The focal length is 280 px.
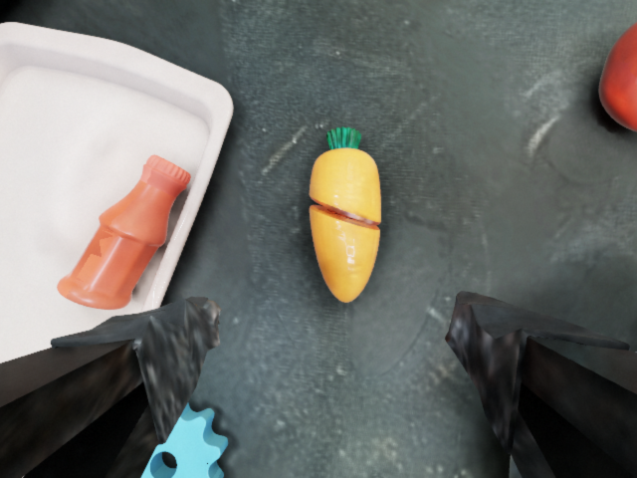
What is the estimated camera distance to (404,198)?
153 mm

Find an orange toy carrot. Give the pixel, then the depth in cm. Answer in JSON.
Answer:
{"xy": [333, 173], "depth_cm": 12.4}

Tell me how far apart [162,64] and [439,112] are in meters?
0.16

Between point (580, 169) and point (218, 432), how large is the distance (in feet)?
0.78

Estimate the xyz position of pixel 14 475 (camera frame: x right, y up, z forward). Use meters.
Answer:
(-0.035, -0.027, 0.036)

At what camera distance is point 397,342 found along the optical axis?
0.14 metres

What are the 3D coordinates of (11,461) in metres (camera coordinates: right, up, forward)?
(-0.035, -0.026, 0.036)

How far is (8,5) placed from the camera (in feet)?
0.63

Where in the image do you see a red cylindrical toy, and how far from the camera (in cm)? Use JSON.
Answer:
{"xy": [110, 252], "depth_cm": 13.4}

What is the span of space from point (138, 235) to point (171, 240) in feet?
0.05

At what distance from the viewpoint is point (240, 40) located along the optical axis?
17.5 centimetres

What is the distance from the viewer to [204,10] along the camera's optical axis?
0.18 m

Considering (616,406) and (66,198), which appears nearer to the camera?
(616,406)

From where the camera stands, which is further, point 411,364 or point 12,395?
point 411,364

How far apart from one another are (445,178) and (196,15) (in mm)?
179

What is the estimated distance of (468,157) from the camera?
0.501ft

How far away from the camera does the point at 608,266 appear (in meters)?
0.14

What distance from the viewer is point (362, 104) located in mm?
163

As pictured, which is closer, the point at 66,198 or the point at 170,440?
the point at 170,440
